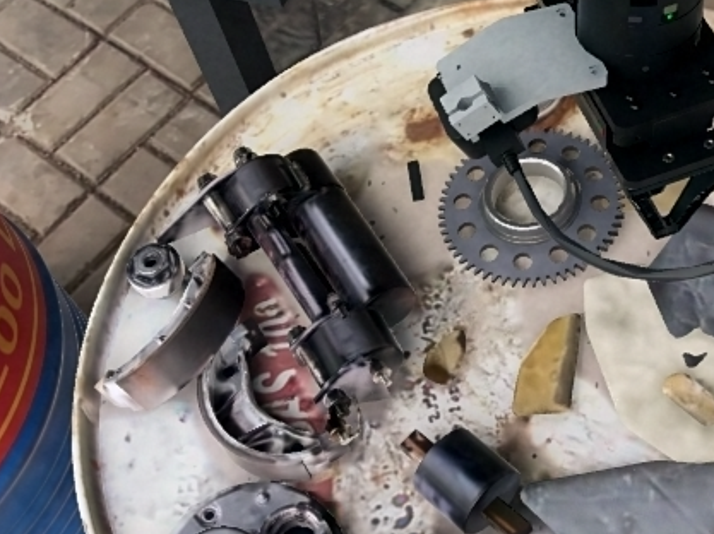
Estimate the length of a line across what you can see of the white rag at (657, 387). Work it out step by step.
Real span ≈ 7.6 cm
Opposite edges: (630, 429), (699, 327)
Span in the image = √((699 − 630)² + (429 − 327)²) = 123 px
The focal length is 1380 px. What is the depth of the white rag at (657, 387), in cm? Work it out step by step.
Depth = focal length × real span / span in the image = 1380 × 7.6 / 123 = 85.3 cm
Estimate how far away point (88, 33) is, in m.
2.276
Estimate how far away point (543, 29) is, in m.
0.650
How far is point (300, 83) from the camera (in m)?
0.964
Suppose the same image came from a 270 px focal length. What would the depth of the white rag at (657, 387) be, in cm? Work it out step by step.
Depth = focal length × real span / span in the image = 270 × 7.6 / 123 = 16.7 cm
